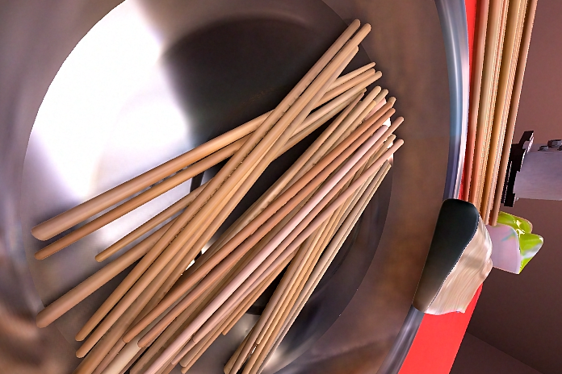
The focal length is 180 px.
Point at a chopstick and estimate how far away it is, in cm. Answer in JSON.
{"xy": [54, 226], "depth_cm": 7.2}
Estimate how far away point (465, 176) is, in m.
0.217
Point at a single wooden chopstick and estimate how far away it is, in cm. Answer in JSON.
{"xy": [265, 229], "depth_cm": 11.5}
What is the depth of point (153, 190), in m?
0.090
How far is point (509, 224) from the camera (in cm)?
33.3
